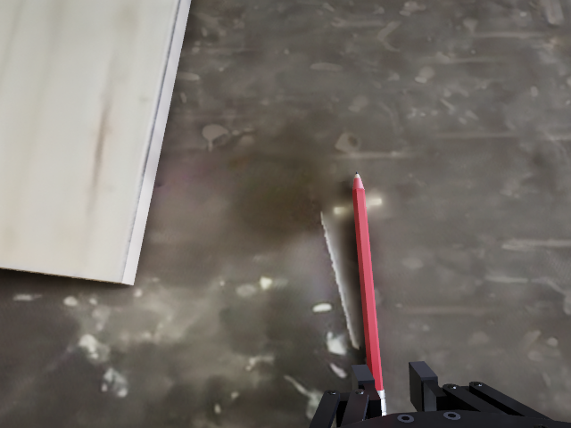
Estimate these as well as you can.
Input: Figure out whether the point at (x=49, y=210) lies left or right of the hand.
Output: Should be left.
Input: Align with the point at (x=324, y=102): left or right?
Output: Left for the point at (x=324, y=102).
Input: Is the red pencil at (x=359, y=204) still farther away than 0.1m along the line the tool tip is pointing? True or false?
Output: false
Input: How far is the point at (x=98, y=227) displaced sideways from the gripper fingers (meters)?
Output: Close to 0.140m to the left.
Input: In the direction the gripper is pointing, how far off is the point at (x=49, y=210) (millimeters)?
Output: 34mm ahead.
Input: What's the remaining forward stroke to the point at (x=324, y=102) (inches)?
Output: It's 2.6in.
